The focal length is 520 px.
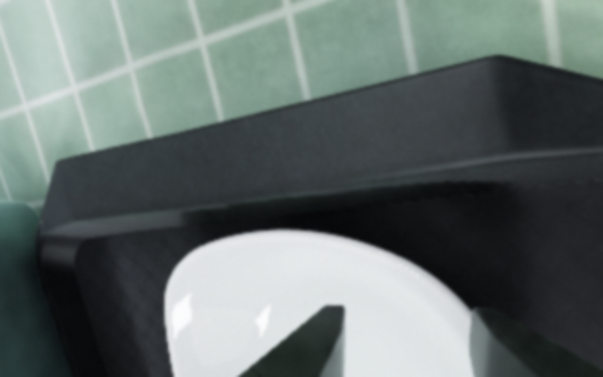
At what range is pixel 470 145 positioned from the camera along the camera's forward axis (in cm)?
12.2

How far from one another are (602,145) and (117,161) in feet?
0.49

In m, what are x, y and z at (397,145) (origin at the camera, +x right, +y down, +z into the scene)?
(0.025, -0.010, 0.132)

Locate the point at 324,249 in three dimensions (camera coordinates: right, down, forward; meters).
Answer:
(0.007, 0.018, 0.151)

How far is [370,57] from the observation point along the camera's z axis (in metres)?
0.17

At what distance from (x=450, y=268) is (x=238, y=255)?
68mm

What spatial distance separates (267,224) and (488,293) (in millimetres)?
83

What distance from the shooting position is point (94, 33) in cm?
22.8

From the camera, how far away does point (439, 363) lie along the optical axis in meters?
0.17

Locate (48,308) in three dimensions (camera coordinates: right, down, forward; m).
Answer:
(-0.127, 0.061, 0.267)

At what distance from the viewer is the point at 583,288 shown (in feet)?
0.47

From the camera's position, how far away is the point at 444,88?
4.82 inches

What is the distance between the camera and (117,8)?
0.22 m

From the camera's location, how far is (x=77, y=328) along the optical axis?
26.8 centimetres

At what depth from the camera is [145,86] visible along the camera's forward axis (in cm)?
21.9

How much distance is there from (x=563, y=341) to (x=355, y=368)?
7.1cm
